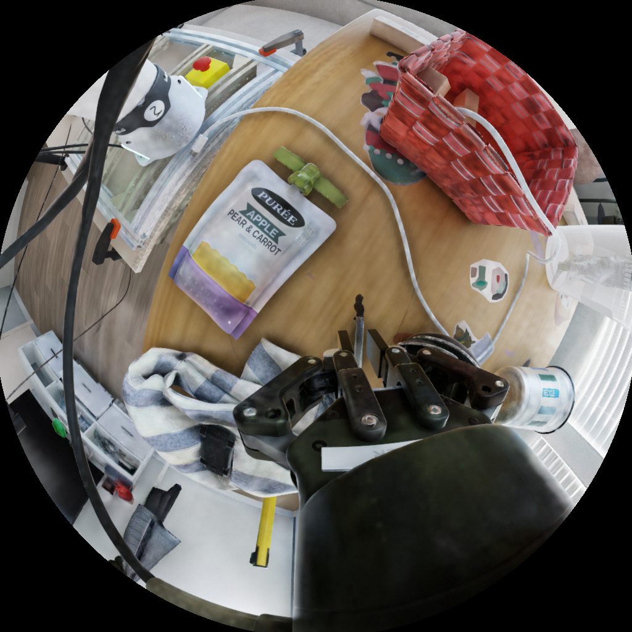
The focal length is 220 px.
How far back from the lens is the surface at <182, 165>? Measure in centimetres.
Close to 28.4 centimetres.
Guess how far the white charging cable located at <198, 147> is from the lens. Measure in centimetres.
About 12.7 centimetres from the camera.
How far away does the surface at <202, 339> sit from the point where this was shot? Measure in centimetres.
About 18.0 centimetres from the camera.
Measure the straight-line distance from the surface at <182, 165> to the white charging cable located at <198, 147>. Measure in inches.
Around 9.9 inches.
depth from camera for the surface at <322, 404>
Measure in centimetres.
Maybe 18.9 centimetres.
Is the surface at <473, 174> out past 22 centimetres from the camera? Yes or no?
No
